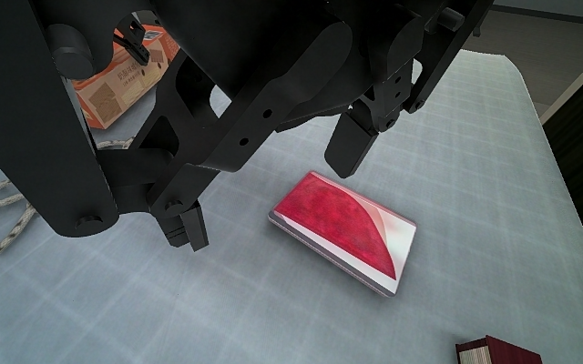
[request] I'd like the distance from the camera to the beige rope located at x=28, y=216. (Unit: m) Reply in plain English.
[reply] 0.222m, roughly.
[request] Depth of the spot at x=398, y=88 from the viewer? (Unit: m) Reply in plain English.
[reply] It's 0.084m away.
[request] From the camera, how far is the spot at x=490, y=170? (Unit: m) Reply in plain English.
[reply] Close to 0.302m.
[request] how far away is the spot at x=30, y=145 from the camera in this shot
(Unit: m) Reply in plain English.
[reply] 0.038m.
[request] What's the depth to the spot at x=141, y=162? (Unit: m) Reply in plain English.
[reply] It's roughly 0.069m from the lens.
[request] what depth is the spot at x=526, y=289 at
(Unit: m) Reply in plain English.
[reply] 0.204m.
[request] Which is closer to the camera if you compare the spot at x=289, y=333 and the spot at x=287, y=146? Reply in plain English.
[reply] Going with the spot at x=289, y=333.
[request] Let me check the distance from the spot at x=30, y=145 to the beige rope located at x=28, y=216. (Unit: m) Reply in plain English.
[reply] Straight line: 0.275m.
